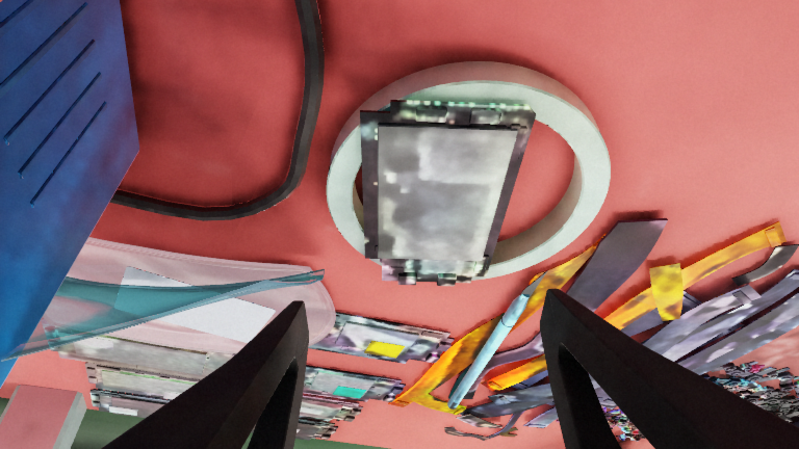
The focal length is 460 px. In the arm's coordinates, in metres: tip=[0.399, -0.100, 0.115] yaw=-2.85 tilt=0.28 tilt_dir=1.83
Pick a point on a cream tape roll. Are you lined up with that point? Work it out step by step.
Cream tape roll: pixel (483, 89)
Spot straight below the gripper: (420, 187)
Error right in the image ≈ 0.017 m
Error up in the image ≈ 0.036 m
Image right, in the arm's axes = (cos(yaw), sin(yaw)) = (cos(-2.85), sin(-2.85)) = (-0.958, -0.287)
Image up, in the arm's axes = (-sin(yaw), cos(yaw)) = (0.287, -0.958)
Move = error right × image right + error up × image up = 0.017 × (-0.958, -0.287) + 0.036 × (0.287, -0.958) = (-0.006, -0.039) m
Goal = tip + move = (0.399, -0.100) + (-0.006, -0.039) = (0.393, -0.139) m
Distance to move = √((-0.006)² + (-0.039)²) = 0.039 m
Lined up (within 0.02 m)? 0.039 ≥ 0.02, so no
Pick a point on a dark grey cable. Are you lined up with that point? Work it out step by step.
Dark grey cable: pixel (314, 59)
Spot straight below the gripper: (420, 187)
Error right in the image ≈ -0.032 m
Error up in the image ≈ 0.042 m
Image right, in the arm's axes = (cos(yaw), sin(yaw)) = (cos(-2.85), sin(-2.85)) = (-0.958, -0.287)
Image up, in the arm's axes = (-sin(yaw), cos(yaw)) = (0.287, -0.958)
Move = error right × image right + error up × image up = -0.032 × (-0.958, -0.287) + 0.042 × (0.287, -0.958) = (0.043, -0.031) m
Goal = tip + move = (0.399, -0.100) + (0.043, -0.031) = (0.442, -0.131) m
Distance to move = √(0.043² + (-0.031)²) = 0.053 m
Lined up (within 0.02 m)? 0.053 ≥ 0.02, so no
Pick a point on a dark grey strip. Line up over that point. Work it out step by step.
Dark grey strip: pixel (627, 240)
Spot straight below the gripper: (420, 187)
Error right in the image ≈ 0.090 m
Error up in the image ≈ -0.042 m
Image right, in the arm's axes = (cos(yaw), sin(yaw)) = (cos(-2.85), sin(-2.85)) = (-0.958, -0.287)
Image up, in the arm's axes = (-sin(yaw), cos(yaw)) = (0.287, -0.958)
Move = error right × image right + error up × image up = 0.090 × (-0.958, -0.287) + (-0.042) × (0.287, -0.958) = (-0.098, 0.014) m
Goal = tip + move = (0.399, -0.100) + (-0.098, 0.014) = (0.301, -0.086) m
Distance to move = √((-0.098)² + 0.014²) = 0.099 m
Lined up before moving (within 0.02 m)? 0.099 ≥ 0.02, so no
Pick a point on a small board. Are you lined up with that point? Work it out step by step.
Small board: pixel (400, 348)
Spot straight below the gripper: (420, 187)
Error right in the image ≈ -0.007 m
Error up in the image ≈ -0.145 m
Image right, in the arm's axes = (cos(yaw), sin(yaw)) = (cos(-2.85), sin(-2.85)) = (-0.958, -0.287)
Image up, in the arm's axes = (-sin(yaw), cos(yaw)) = (0.287, -0.958)
Move = error right × image right + error up × image up = -0.007 × (-0.958, -0.287) + (-0.145) × (0.287, -0.958) = (-0.035, 0.141) m
Goal = tip + move = (0.399, -0.100) + (-0.035, 0.141) = (0.364, 0.041) m
Distance to move = √((-0.035)² + 0.141²) = 0.145 m
Lined up (within 0.02 m)? 0.145 ≥ 0.02, so no
